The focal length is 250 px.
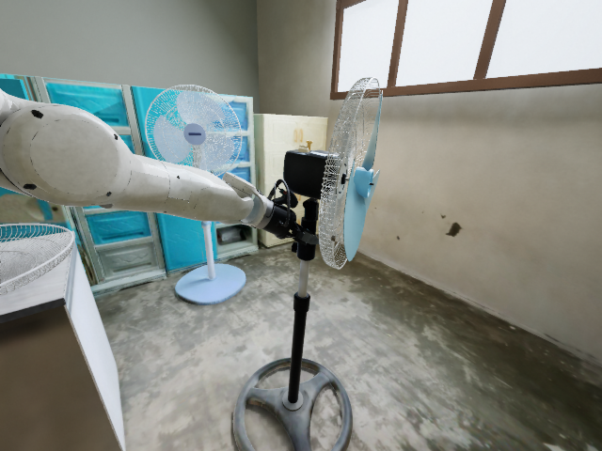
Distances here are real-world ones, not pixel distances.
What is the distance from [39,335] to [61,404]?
0.21 meters

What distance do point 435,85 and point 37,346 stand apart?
190.2cm

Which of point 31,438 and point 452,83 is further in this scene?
point 452,83

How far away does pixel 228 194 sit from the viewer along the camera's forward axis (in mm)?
467

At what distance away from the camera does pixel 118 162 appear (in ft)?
0.94

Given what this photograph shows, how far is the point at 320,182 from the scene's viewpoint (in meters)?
0.61

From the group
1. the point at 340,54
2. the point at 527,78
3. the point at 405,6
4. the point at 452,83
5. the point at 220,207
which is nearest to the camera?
the point at 220,207

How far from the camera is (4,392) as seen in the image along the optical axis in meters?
0.53

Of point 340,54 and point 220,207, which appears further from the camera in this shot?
point 340,54

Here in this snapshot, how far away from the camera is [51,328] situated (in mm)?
546

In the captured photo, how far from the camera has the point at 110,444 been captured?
718 millimetres

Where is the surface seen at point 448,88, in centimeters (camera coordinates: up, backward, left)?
(74.6, -137.2, -80.3)

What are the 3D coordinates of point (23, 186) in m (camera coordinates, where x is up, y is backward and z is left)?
(0.036, -0.230, 0.253)

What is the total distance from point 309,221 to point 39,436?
0.83 metres

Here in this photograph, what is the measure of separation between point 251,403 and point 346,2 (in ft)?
7.83

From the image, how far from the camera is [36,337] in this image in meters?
0.54

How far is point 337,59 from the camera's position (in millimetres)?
1879
